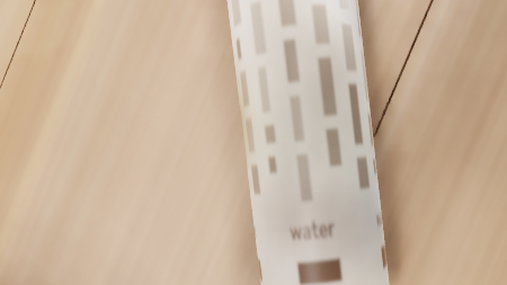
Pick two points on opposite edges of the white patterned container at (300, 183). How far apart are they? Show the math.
Actual size ≈ 4.7 cm
Edges: (250, 189), (377, 175)
Size in the image = √((377 − 250)² + (189 − 175)²) = 128 px
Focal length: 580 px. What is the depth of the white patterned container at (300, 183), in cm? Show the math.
Distance = focal length × actual size / size in the image = 580 × 4.7 / 128 = 21.3 cm
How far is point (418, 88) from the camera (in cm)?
24.8
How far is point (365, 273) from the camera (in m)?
0.206
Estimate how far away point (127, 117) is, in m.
0.248
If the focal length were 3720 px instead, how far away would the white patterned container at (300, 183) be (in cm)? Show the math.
Distance = focal length × actual size / size in the image = 3720 × 4.7 / 128 = 136.6 cm
